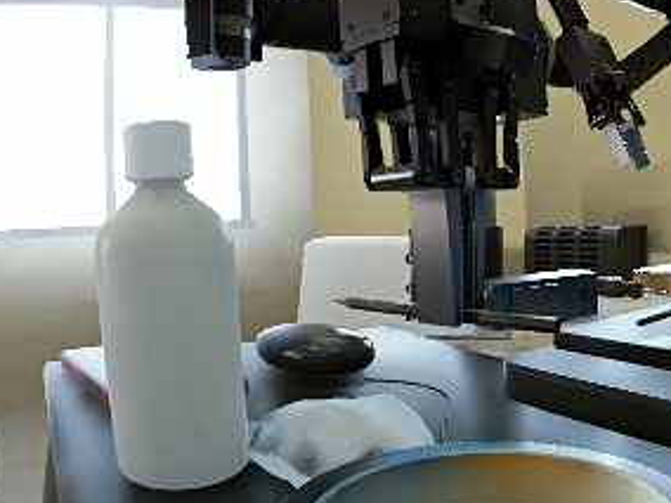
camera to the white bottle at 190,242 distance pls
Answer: It's roughly 21.5 centimetres from the lens.
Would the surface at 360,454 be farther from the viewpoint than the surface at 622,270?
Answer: No
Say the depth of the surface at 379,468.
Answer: Its depth is about 13.1 centimetres.
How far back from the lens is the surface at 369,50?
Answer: About 25.6 centimetres from the camera.
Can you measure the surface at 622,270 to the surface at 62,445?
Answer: Straight line: 160.2 centimetres.
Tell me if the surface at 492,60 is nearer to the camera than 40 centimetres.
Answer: Yes
